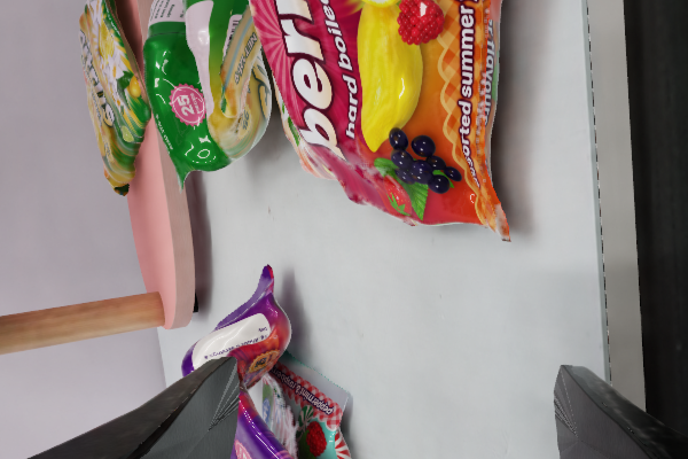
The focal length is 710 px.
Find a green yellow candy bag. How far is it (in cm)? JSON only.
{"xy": [220, 119], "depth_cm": 28.3}
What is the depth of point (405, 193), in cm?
22.0
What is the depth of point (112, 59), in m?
0.51
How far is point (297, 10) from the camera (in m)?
0.22
